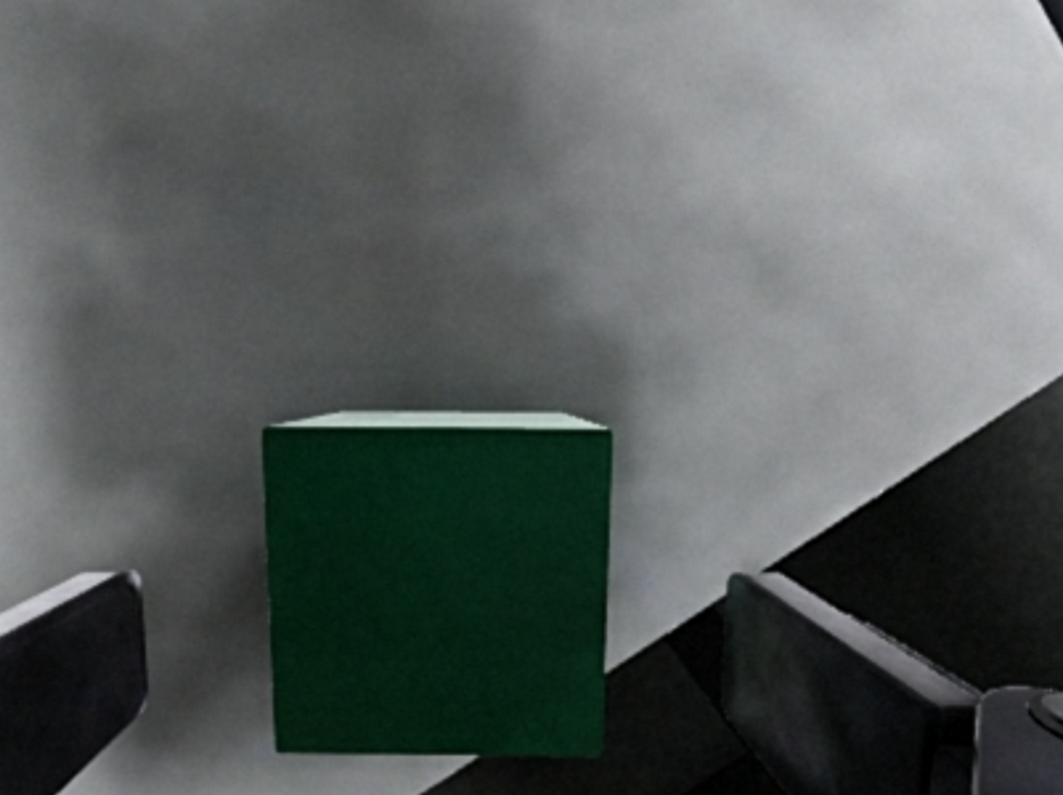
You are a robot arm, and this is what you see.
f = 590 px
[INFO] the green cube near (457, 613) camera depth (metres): 0.09
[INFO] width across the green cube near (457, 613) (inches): 2
